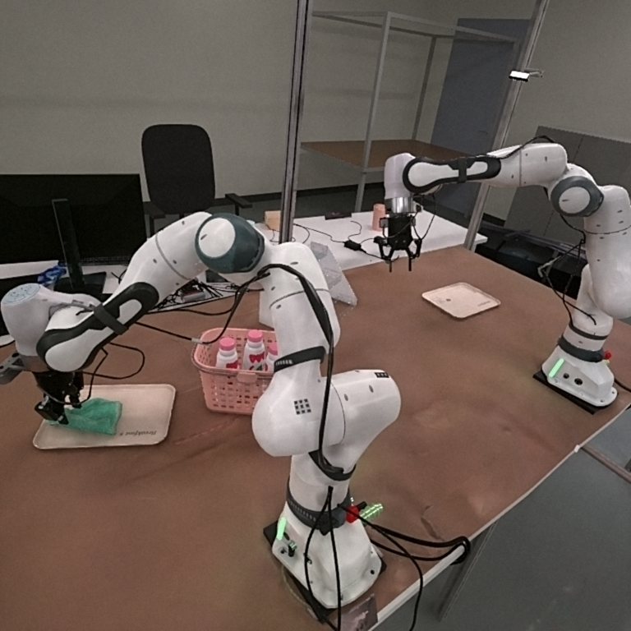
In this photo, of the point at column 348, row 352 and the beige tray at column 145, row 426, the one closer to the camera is the beige tray at column 145, row 426.
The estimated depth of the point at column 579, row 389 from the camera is 4.5ft.
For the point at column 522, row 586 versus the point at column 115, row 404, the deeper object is the point at column 522, row 586.
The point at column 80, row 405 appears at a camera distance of 3.5ft.
